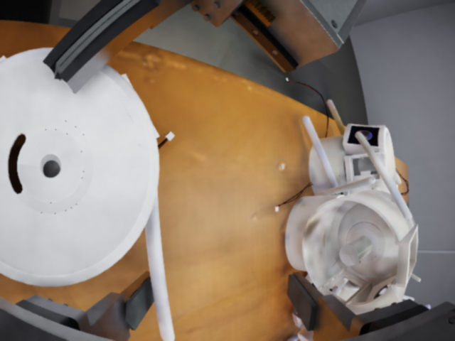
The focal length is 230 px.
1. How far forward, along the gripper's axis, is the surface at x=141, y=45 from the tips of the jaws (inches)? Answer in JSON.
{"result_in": 0.4}
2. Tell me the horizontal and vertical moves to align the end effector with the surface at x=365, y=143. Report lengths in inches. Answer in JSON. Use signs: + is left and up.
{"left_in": -5.2, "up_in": 3.9}
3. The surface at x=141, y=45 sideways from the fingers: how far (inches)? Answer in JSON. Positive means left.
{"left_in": 2.4}
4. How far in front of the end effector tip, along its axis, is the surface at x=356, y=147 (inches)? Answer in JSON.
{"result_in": 4.6}
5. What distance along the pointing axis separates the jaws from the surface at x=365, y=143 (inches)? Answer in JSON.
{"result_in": 2.3}
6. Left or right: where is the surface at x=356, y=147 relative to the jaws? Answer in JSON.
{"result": "right"}
